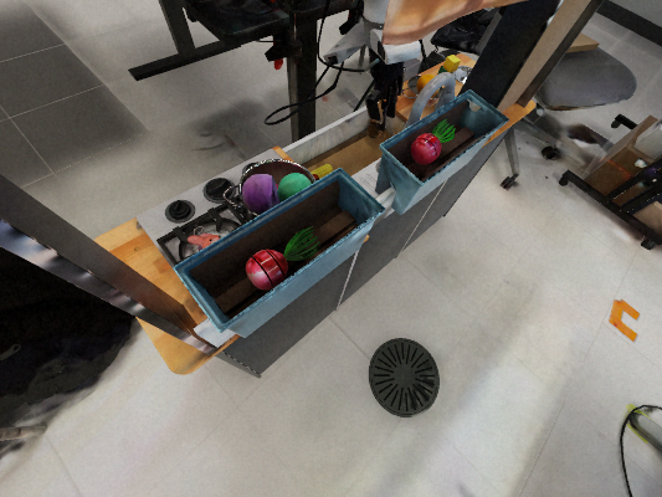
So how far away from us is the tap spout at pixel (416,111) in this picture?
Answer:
roughly 51.5 cm
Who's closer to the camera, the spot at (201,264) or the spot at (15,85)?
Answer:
the spot at (201,264)
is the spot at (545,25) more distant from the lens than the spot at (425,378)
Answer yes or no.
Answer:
no
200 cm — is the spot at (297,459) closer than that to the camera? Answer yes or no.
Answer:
yes
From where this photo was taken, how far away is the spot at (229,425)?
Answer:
roughly 91.8 cm
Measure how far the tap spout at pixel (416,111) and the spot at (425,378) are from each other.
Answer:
roughly 87.3 cm
